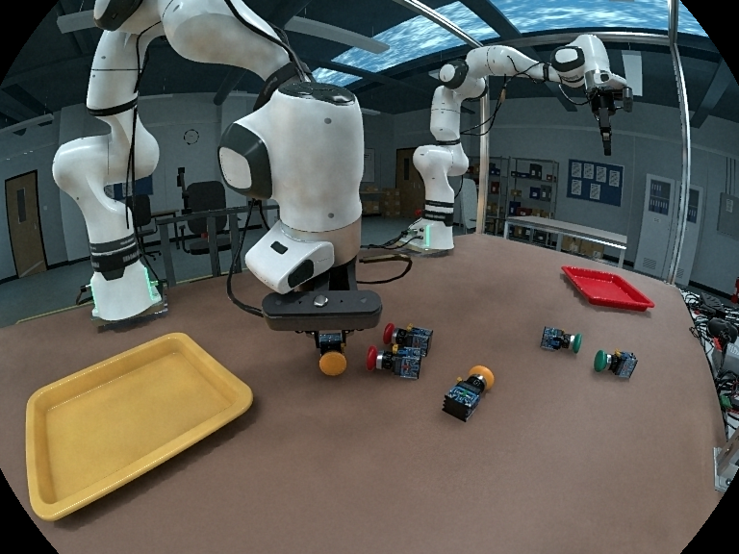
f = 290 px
Q: How far back from the lens is the surface at x=594, y=449 in millimeters? Digits only.
A: 227
Q: What's the camera depth reading for the red tray located at x=604, y=285 in millimeters? Digits only.
A: 775
Q: When you look at this picture and think about how far things are from the camera, which would you say is nearer, the surface at x=679, y=229 or the yellow tray located at x=119, y=432?
A: yellow tray located at x=119, y=432
Q: From where the camera sits, does the surface at x=369, y=304 lie nearer than the surface at x=499, y=284?
A: yes
Q: How far into the scene is the surface at x=493, y=301, counting from the camera in millimeters? Digits only.
A: 668
Q: What depth would a depth sensor at the camera report for the surface at x=369, y=323 in millimeters? Digits only.
A: 287
